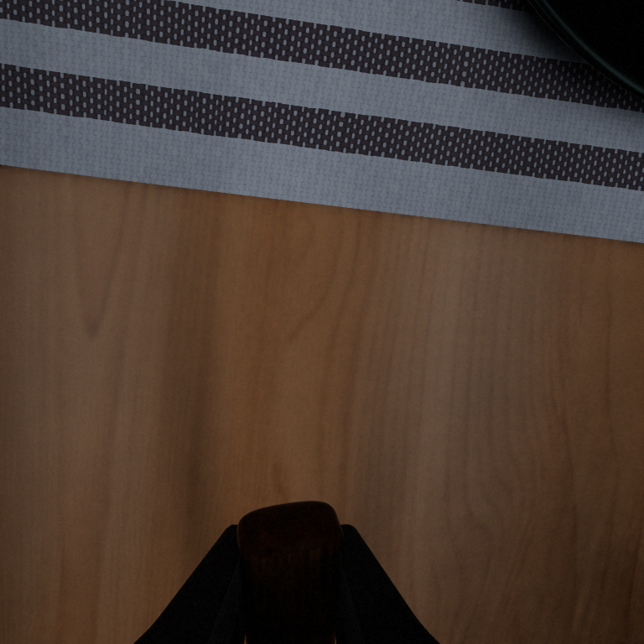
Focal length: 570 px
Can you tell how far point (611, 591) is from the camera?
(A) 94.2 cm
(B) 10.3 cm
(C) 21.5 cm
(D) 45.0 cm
C
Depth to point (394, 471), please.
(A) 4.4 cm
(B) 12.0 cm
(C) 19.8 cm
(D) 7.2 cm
C
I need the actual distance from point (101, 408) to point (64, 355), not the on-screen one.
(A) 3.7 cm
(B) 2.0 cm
B
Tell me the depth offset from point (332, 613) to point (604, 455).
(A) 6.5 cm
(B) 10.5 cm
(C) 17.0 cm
B
